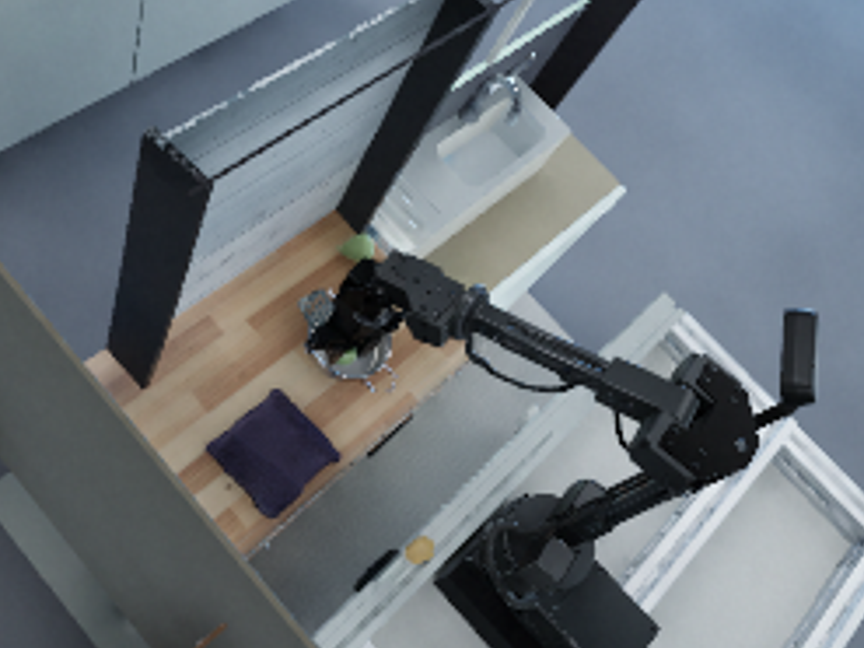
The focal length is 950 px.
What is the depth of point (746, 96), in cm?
223.2
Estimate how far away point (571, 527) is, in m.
0.886
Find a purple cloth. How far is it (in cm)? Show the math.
Pixel: (281, 439)
Edge pixels: (238, 484), (311, 421)
Size in pixels = √((311 − 238)² + (484 − 421)²) = 96 px
Real size ≈ 10.4 cm
Depth = focal length × real size / size in pixels = 950 × 10.4 / 96 = 102.9 cm
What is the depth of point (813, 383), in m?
0.756
